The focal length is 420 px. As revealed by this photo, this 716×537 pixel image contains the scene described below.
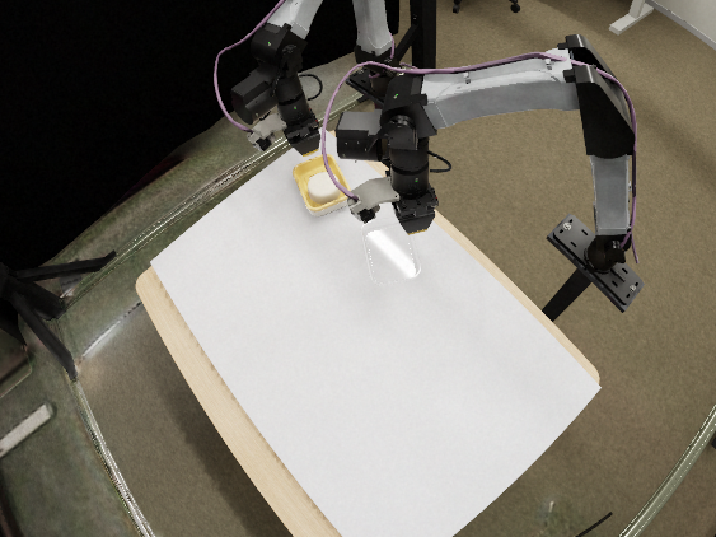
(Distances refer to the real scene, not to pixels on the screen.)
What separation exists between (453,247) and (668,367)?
1064mm

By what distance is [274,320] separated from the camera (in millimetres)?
761

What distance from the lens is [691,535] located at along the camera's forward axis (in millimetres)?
910

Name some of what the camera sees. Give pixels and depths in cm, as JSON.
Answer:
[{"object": "clear plastic container", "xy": [401, 266], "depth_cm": 77.8}]

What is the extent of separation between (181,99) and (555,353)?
158.9 cm

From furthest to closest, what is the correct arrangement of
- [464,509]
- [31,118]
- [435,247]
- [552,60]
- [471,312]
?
[31,118] > [435,247] > [471,312] > [464,509] > [552,60]

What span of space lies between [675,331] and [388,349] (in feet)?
4.015

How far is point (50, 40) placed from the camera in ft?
2.987

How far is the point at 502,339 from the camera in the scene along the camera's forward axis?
70.1cm

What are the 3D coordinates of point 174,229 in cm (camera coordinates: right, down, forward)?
(-75.6, -16.5, 162.6)

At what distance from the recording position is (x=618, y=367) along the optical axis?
1.207 meters

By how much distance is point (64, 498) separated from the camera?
117.8cm

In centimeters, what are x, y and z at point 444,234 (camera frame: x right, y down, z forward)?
(16.7, -6.5, 79.9)

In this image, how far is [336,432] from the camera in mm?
664

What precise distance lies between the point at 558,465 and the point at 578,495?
12.5cm

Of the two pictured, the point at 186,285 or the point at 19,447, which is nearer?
the point at 186,285

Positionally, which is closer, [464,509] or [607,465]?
[464,509]

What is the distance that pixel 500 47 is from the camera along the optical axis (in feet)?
6.282
